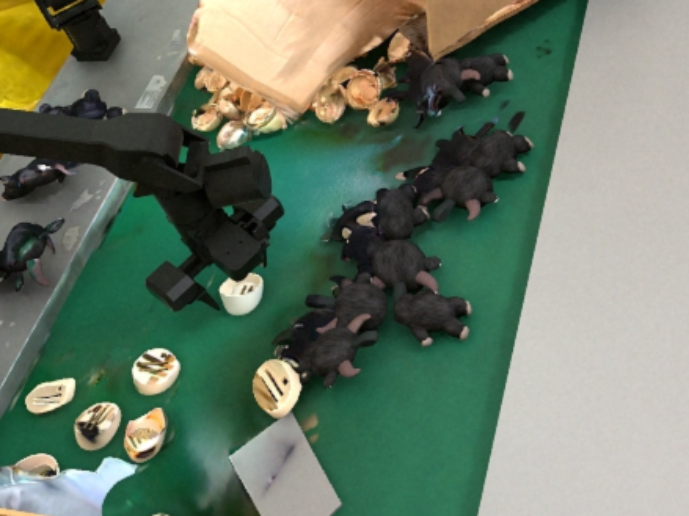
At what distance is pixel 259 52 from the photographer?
56.61 inches

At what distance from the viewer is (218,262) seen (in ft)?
3.85

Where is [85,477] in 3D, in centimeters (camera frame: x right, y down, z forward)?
(-30.3, 25.8, 119.0)

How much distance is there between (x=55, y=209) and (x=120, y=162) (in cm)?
45.2

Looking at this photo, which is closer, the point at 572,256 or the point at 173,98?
the point at 572,256

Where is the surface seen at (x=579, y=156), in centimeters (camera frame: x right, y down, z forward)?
(30.2, -13.1, 126.8)

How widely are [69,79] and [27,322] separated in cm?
52.6

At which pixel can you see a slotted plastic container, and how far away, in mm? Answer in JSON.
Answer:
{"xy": [237, 301], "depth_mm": 1285}

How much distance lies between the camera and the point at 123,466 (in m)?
1.20

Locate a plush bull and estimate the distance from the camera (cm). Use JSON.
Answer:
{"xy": [328, 363], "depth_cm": 113.9}

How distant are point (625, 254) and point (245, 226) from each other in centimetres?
44.5

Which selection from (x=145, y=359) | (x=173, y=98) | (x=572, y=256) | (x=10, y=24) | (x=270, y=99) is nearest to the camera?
(x=572, y=256)

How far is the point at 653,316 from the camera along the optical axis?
1.08 m

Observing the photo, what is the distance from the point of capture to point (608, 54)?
1.38 m

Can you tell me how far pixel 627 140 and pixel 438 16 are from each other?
30.5cm

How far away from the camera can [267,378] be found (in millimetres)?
1175

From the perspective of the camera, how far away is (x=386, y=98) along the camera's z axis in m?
1.45

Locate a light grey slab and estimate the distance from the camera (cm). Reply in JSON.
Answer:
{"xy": [295, 493], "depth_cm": 110.2}

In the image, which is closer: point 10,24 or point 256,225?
point 256,225

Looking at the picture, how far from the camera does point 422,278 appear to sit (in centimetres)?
121.4
